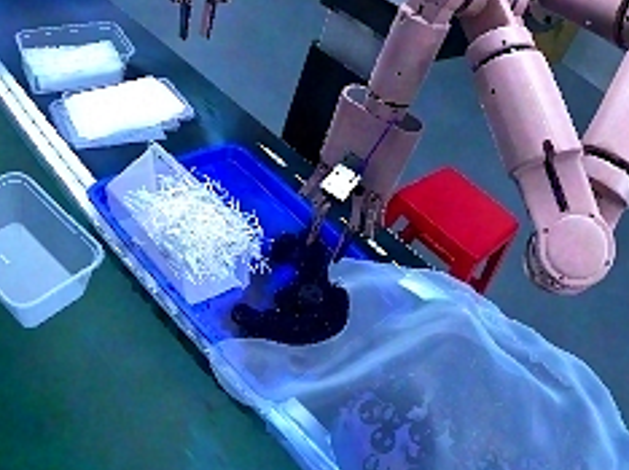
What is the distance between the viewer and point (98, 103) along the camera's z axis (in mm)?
841

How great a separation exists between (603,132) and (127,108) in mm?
672

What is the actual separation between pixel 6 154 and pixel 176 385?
1.430 feet

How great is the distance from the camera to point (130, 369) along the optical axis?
0.58 m

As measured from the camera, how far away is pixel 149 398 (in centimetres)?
55.9

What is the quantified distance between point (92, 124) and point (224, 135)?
0.21 m

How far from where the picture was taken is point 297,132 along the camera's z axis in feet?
3.26

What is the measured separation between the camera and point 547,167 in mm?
447

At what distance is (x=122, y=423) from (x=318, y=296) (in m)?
0.25

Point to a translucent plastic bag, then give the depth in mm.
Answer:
(444, 420), 446 mm

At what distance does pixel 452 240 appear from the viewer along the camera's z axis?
1378 mm

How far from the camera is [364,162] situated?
0.57m

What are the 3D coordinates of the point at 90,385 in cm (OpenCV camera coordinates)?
(-23.0, 15.0, 54.9)

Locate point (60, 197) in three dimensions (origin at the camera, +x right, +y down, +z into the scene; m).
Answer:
(-0.337, -0.052, 0.722)

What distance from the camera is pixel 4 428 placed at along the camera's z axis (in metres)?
0.48
